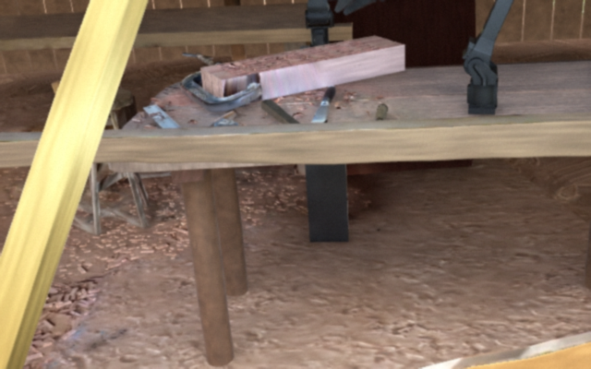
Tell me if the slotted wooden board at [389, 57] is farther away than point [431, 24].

no

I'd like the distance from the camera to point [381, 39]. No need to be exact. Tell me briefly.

Looking through the camera, point [381, 39] is about 2.1m away.

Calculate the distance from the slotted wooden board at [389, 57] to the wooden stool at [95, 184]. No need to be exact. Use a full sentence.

A straight line from the slotted wooden board at [389, 57] to the wooden stool at [95, 184] would be 1.3m long.

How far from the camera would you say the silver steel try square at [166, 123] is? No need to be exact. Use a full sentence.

The camera depth at the silver steel try square at [166, 123] is 1.7m.

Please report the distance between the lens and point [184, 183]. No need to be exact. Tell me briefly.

Point [184, 183] is at a depth of 1.7m.

